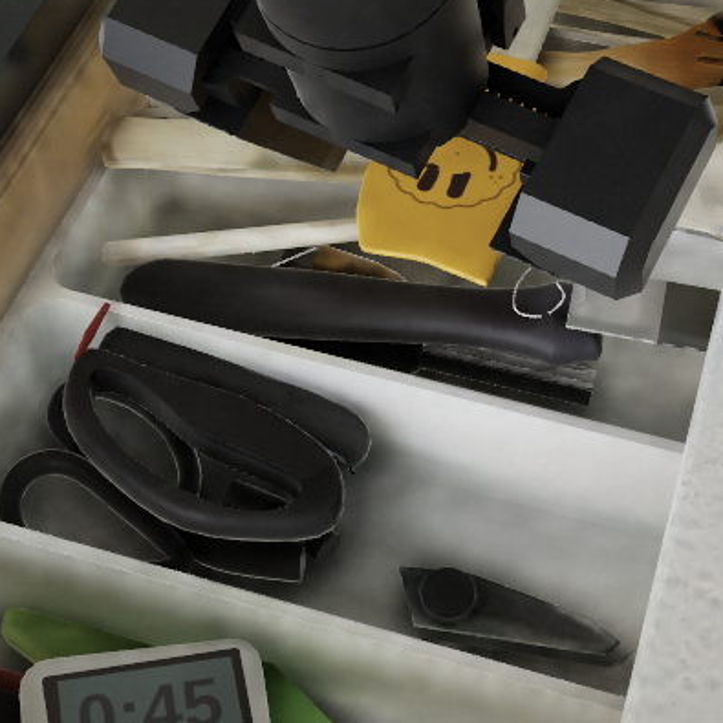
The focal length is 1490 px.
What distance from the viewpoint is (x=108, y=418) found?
548mm

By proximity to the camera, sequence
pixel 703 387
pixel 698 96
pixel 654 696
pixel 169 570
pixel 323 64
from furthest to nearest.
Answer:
pixel 169 570 → pixel 698 96 → pixel 323 64 → pixel 703 387 → pixel 654 696

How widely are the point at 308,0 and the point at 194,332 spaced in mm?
183

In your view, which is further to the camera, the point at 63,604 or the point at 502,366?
the point at 502,366

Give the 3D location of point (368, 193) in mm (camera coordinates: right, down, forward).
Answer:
(3, -60, 533)

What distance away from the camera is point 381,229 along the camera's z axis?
0.522 meters

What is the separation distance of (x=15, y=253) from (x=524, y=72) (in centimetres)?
20.3

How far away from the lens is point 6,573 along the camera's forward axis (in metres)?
0.484

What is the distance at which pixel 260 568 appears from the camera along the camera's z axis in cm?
49.2

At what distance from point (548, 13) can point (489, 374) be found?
6.21 inches

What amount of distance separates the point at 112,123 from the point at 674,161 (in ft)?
0.804

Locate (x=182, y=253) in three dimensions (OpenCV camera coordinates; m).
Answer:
(-0.067, -0.040, 0.557)

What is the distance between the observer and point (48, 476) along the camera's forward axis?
0.534m

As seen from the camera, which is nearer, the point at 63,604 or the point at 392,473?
the point at 63,604

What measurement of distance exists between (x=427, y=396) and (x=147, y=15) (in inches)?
6.02

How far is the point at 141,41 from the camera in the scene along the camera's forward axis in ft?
1.497

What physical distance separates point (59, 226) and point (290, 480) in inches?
5.56

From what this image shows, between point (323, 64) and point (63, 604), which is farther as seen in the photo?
point (63, 604)

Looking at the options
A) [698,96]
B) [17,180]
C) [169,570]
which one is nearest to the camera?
[698,96]

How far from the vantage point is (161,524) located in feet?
1.616

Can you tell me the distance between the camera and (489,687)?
1.447 ft

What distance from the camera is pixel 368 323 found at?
20.86 inches

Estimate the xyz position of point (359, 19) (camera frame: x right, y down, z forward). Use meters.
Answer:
(0.000, -0.083, 0.363)
